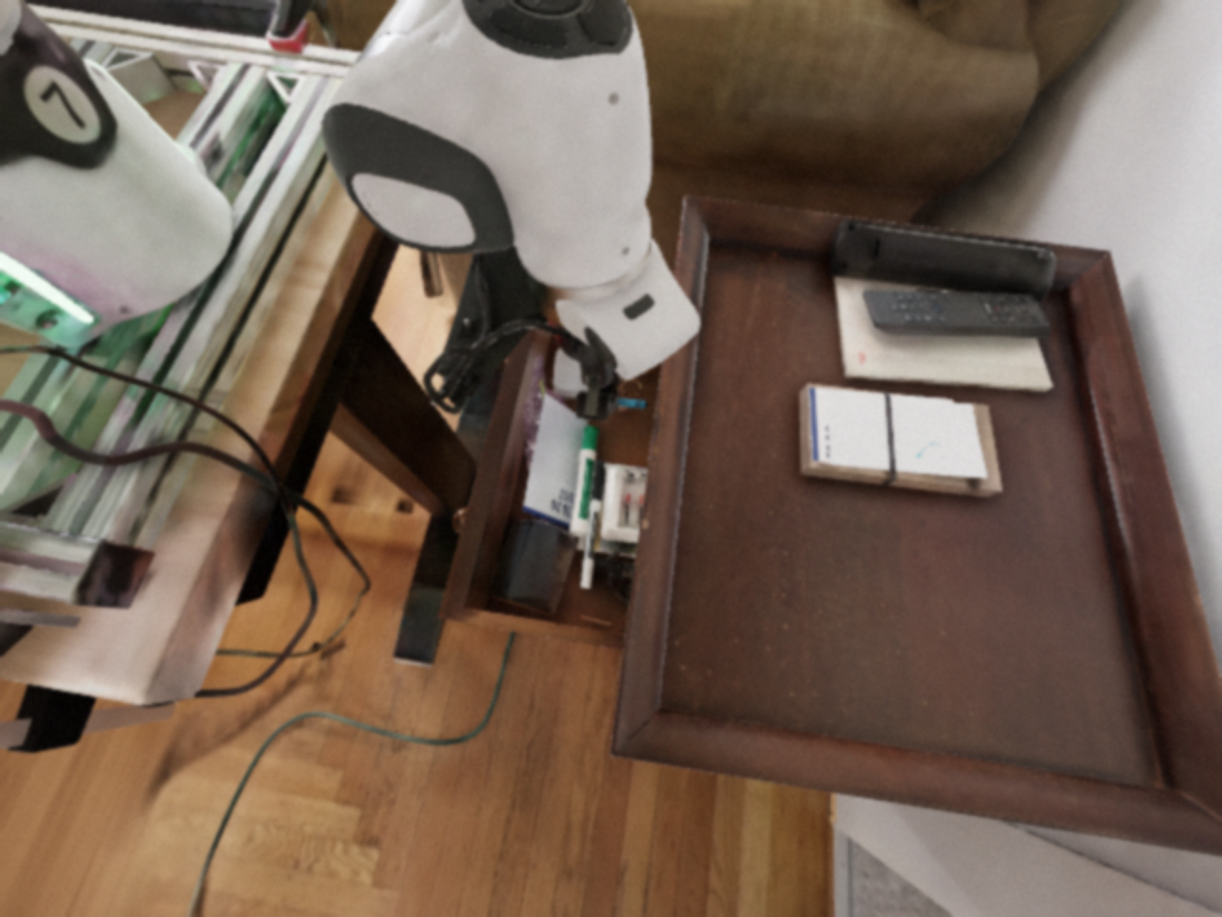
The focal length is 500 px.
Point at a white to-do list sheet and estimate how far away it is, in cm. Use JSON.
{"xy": [560, 490], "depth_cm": 51.8}
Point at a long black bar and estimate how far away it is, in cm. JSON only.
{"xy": [942, 258], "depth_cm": 47.6}
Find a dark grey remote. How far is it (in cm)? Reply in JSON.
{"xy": [991, 316], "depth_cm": 46.2}
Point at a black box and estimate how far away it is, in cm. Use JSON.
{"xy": [533, 554], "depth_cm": 47.2}
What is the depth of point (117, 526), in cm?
31.6
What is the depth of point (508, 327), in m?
0.32
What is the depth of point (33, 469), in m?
0.33
